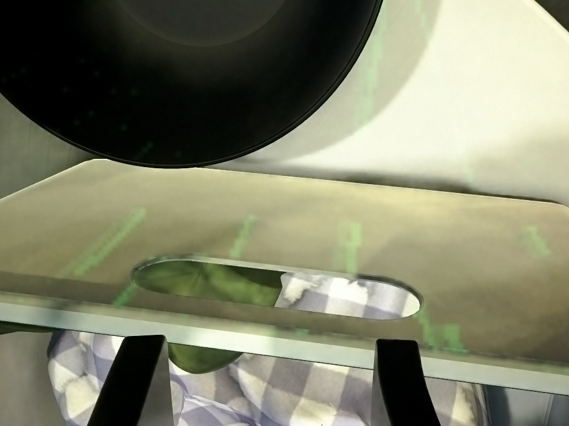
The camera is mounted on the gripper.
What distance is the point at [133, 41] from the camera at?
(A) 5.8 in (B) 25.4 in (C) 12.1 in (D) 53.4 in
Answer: C
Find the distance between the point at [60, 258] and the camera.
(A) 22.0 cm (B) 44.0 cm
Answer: A
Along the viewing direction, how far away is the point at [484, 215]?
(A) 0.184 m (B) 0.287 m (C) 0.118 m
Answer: B
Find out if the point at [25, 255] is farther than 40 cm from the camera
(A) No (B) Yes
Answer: A
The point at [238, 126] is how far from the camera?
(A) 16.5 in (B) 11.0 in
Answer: B
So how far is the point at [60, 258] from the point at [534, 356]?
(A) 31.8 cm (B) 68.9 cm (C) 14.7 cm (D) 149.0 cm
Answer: C
